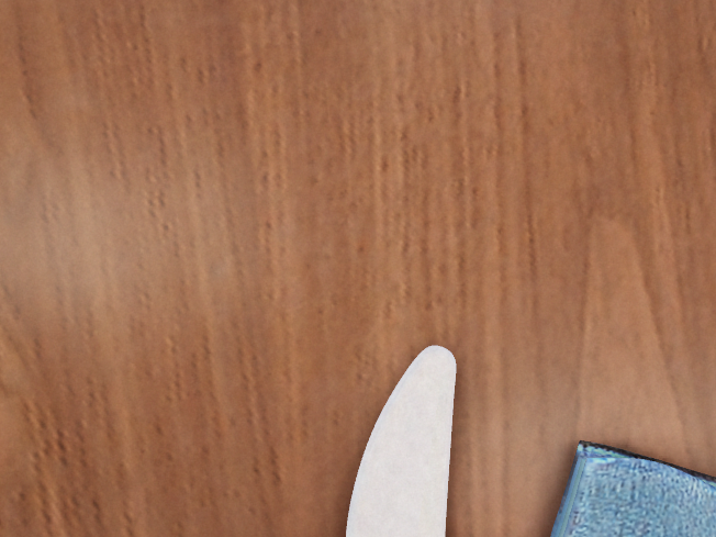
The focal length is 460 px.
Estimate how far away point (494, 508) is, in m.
0.125
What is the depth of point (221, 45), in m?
0.127
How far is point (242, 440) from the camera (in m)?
0.126
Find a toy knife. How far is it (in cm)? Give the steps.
Location: (407, 521)
Edges: (345, 533), (444, 532)
Span in pixels = √((444 − 345)² + (533 − 532)²) = 99 px
Actual span ≈ 2.6 cm
Depth = focal length × actual span / span in pixels = 460 × 2.6 / 99 = 12.1 cm
